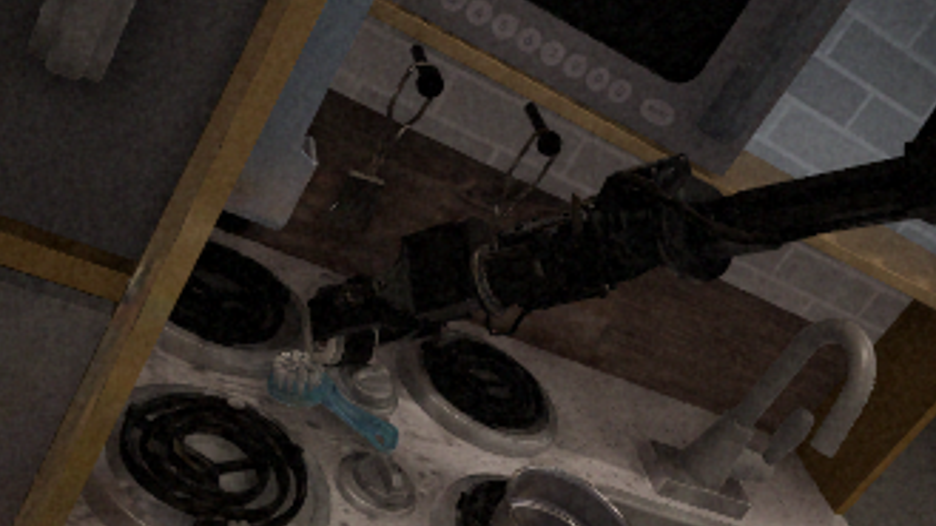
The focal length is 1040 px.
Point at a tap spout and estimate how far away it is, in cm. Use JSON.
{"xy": [795, 359], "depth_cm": 79.7}
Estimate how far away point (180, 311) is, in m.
0.63
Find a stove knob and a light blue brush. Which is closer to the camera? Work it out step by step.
Stove knob: pixel (379, 385), depth: about 69.4 cm
Light blue brush: pixel (297, 379), depth: about 62.7 cm
Depths: 62.7 < 69.4
Closer to the camera: light blue brush
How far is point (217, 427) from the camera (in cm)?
56.5
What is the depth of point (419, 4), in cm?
55.0
